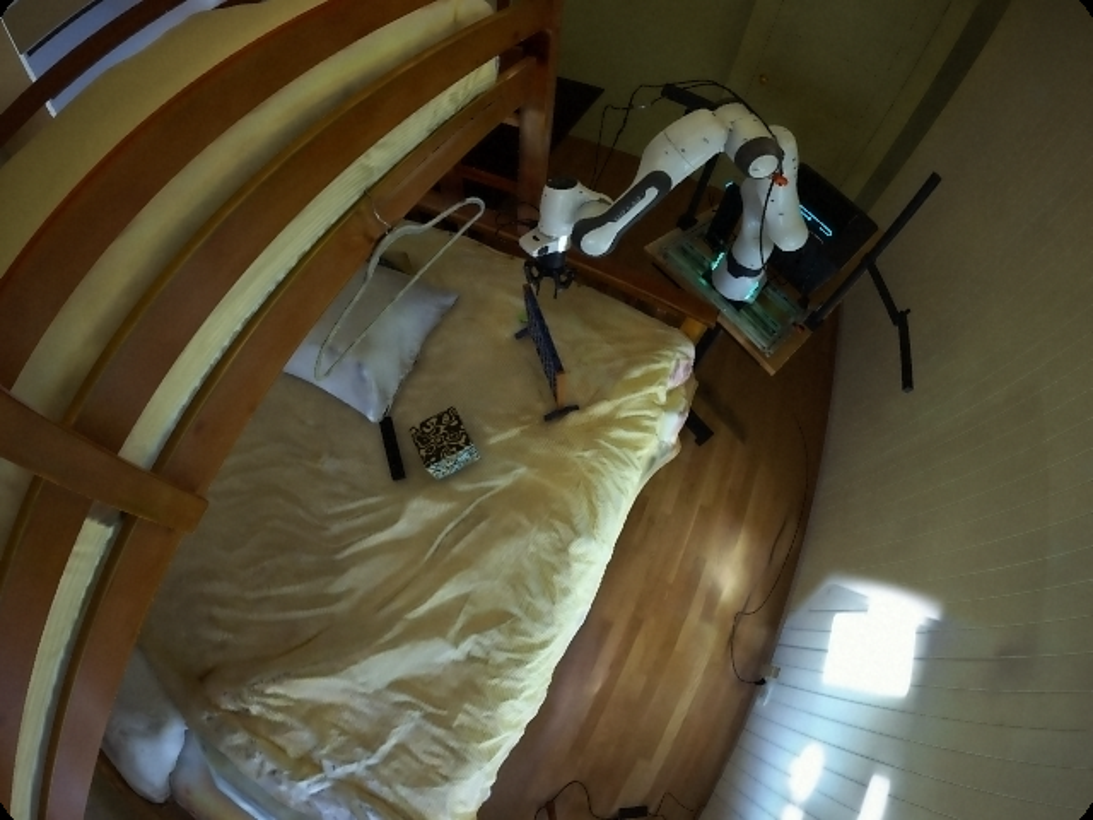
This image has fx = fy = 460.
Question: What does the patterned black box measure across? A rough figure will do.
Answer: ~5 in

Question: Need the farther of the blue gameboard @ 554,364 and the white clothes hanger from the camera.
Answer: the blue gameboard

Question: How far into the scene is the patterned black box, counting from the camera? A rough figure will do.
Answer: ~42 in

